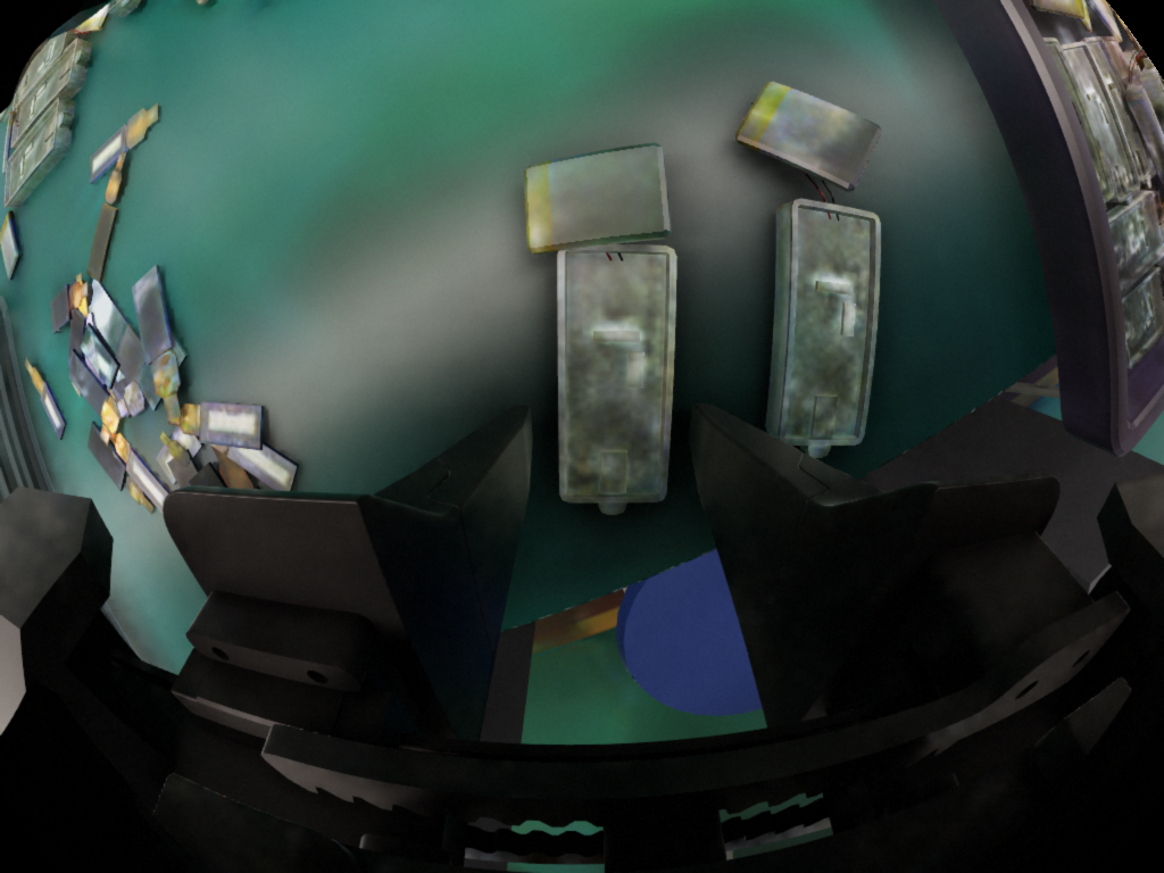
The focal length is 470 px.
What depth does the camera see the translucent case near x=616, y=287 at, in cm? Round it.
10 cm

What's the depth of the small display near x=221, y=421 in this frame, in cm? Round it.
11 cm

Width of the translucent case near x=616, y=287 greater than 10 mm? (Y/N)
Y

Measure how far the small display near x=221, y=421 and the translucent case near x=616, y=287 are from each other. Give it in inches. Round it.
5 in

